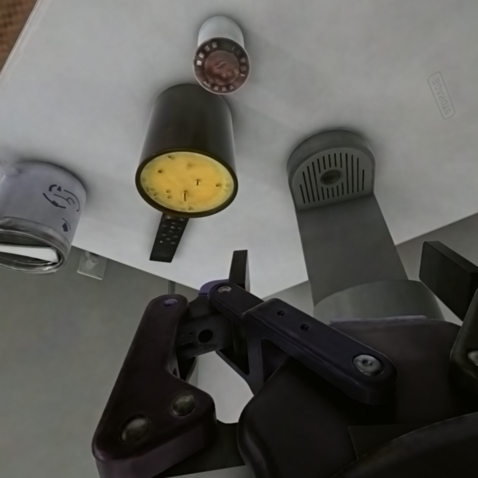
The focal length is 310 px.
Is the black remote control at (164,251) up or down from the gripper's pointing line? down
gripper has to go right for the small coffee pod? Nope
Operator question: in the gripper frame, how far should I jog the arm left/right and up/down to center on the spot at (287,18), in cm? 1.4 to the left / 15.2 up
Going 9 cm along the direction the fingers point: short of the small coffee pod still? Yep
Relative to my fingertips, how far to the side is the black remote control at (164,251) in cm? 19.7 to the left
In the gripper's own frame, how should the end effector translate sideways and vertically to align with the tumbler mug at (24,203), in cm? 28.7 to the left / 1.3 down
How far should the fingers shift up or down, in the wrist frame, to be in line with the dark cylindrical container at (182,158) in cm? 4.0 up
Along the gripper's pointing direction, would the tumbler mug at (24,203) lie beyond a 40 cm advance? Nope
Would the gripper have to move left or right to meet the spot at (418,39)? right
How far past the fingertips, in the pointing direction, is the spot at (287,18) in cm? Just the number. 15.1
